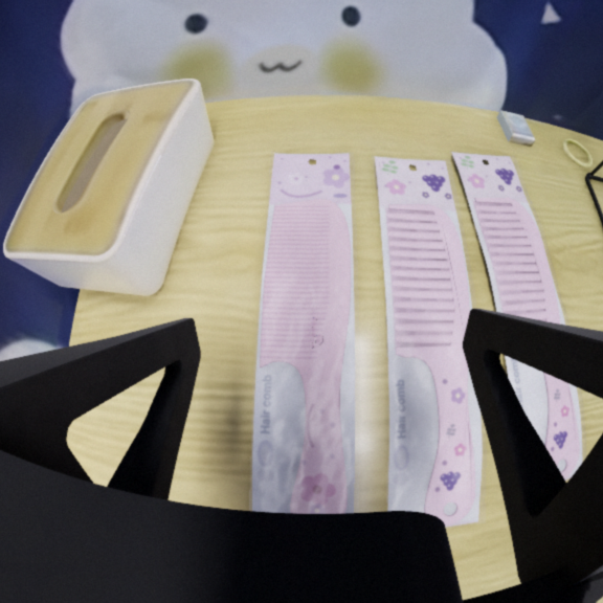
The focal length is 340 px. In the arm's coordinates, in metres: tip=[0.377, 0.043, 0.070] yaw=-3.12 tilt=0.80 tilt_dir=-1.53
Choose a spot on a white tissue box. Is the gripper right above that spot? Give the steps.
White tissue box: pixel (179, 180)
Going straight down, the gripper lands at: (329, 371)
Error right in the picture: about -0.102 m
Error up in the picture: about 0.122 m
Picture right, in the arm's axes = (cos(yaw), sin(yaw)) = (cos(-3.12), sin(-3.12)) = (-1.000, -0.022)
Picture up, in the arm's axes = (-sin(yaw), cos(yaw)) = (0.022, -1.000)
Move = error right * picture right + error up * picture up = -0.102 * (-1.000, -0.022) + 0.122 * (0.022, -1.000) = (0.105, -0.120) m
Target = tip + move = (0.377, 0.043) + (0.105, -0.120) = (0.482, -0.077) m
Distance to move = sqrt(0.105^2 + (-0.120)^2) = 0.159 m
Lined up (within 0.02 m)? 0.159 >= 0.02, so no
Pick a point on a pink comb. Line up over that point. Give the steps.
Pink comb: pixel (520, 245)
Going straight down, the gripper lands at: (329, 371)
Error right in the picture: about 0.141 m
Error up in the picture: about 0.083 m
Picture right, in the arm's axes = (cos(yaw), sin(yaw)) = (cos(-3.12), sin(-3.12)) = (-1.000, -0.022)
Picture up, in the arm's axes = (-sin(yaw), cos(yaw)) = (0.022, -1.000)
Move = error right * picture right + error up * picture up = 0.141 * (-1.000, -0.022) + 0.083 * (0.022, -1.000) = (-0.139, -0.086) m
Target = tip + move = (0.377, 0.043) + (-0.139, -0.086) = (0.238, -0.043) m
Distance to move = sqrt((-0.139)^2 + (-0.086)^2) = 0.163 m
Lined up already (within 0.02 m)? 0.163 >= 0.02, so no
